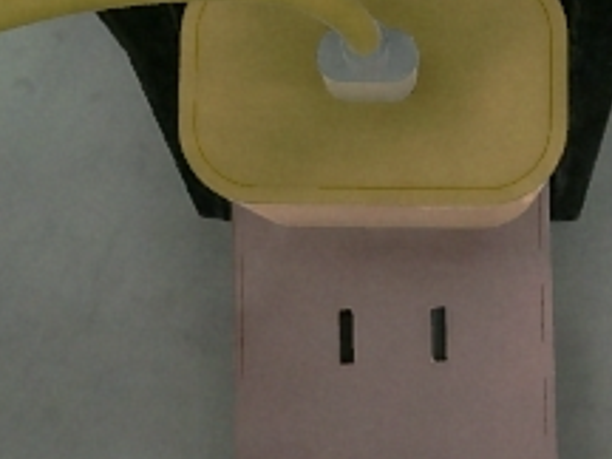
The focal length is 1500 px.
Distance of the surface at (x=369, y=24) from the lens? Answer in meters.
Approximately 0.134 meters
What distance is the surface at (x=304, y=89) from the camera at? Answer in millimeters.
Approximately 166 millimeters
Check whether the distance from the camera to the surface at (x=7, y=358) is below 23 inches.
Yes
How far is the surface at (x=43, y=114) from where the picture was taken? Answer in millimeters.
Approximately 241 millimeters
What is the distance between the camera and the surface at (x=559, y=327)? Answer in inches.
Approximately 9.1 inches
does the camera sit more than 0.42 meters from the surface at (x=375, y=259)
No
